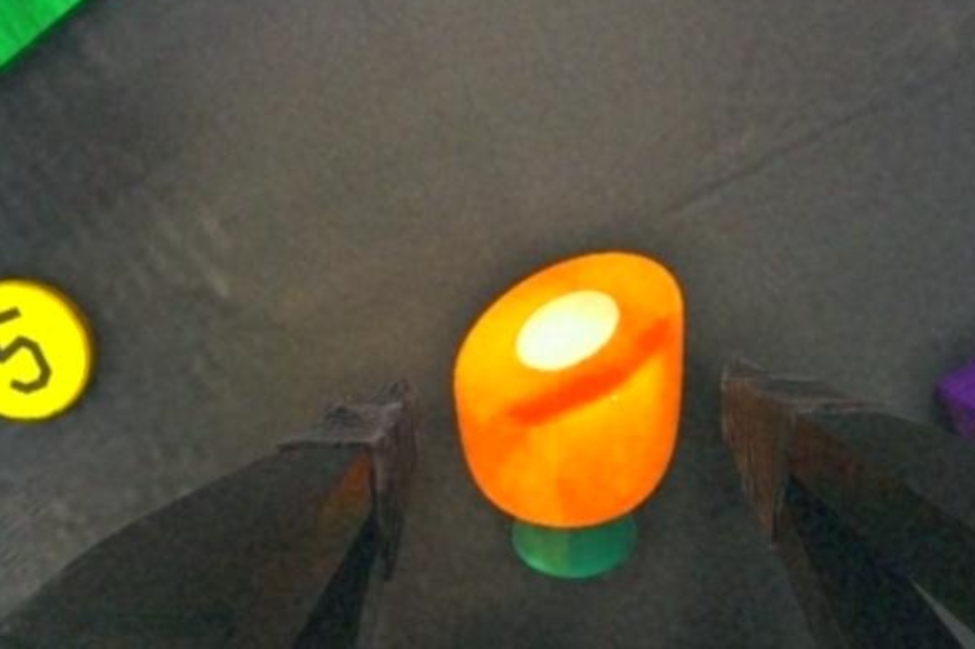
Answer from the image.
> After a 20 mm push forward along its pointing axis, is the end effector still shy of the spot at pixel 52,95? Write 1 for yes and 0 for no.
1
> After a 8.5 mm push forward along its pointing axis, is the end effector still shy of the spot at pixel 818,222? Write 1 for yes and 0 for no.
1
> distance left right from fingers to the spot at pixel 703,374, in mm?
26 mm to the right.
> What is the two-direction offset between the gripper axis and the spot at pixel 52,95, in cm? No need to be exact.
9 cm to the left; 4 cm up.
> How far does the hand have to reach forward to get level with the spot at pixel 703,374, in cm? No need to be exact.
1 cm.
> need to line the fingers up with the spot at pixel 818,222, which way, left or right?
Right.
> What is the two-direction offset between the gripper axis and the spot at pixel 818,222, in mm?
45 mm to the right; 20 mm up.
